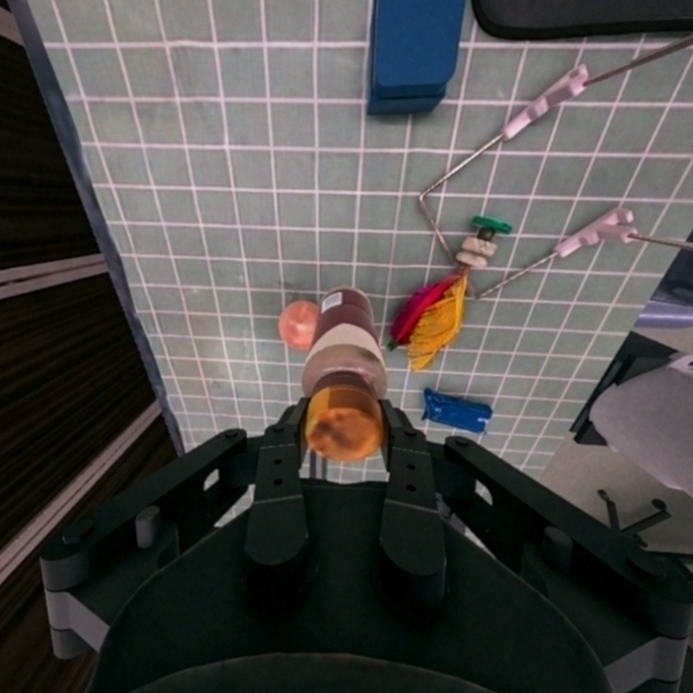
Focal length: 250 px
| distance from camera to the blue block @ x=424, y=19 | 0.17 metres |
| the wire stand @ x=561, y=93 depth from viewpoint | 0.21 metres |
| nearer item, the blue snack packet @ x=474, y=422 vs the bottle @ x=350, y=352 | The bottle |
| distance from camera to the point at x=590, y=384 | 0.40 metres |
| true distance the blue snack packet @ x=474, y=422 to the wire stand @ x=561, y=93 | 0.37 metres |
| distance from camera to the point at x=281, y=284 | 0.32 metres |
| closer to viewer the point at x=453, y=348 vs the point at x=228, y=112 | The point at x=228, y=112 |
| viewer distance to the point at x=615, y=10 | 0.21 metres |
